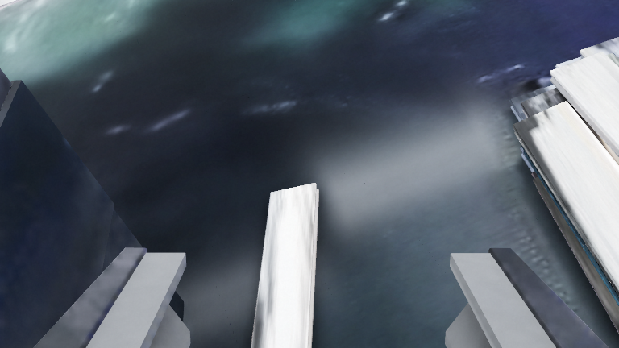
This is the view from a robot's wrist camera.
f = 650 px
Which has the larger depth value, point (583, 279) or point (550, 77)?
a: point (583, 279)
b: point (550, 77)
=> b
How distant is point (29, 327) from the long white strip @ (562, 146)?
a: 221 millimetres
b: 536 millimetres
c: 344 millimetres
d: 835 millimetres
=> a
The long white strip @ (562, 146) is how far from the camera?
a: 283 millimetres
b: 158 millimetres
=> a
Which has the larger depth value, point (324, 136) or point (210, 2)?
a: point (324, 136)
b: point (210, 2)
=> b
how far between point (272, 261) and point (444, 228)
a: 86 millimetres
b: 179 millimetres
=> a
